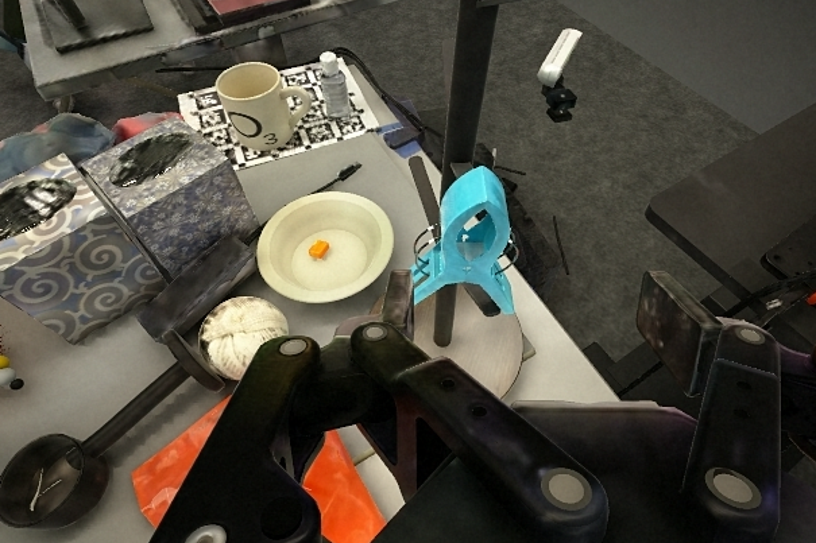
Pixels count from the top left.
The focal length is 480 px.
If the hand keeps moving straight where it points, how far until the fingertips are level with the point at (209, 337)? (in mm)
Around 243 mm forward.
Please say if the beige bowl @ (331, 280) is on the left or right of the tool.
Left, as far as I can tell.
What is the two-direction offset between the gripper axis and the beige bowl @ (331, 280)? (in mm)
To center the beige bowl @ (331, 280) on the tool axis, the gripper moves 148 mm to the left and 173 mm down.
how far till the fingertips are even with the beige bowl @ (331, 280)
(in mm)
Approximately 362 mm.
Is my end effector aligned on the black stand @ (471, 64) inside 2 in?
nope
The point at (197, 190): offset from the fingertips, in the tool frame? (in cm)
In the end effector's own frame, reaching the point at (197, 190) takes a move of 27.5 cm to the left, 5.6 cm down and 33.5 cm forward.
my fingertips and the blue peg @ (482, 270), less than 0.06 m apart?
nope
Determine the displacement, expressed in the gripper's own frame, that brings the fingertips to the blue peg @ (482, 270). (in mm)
It's 3 mm to the left, 35 mm down and 89 mm forward in the gripper's frame.
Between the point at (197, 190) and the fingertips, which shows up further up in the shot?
The point at (197, 190) is further up in the shot.
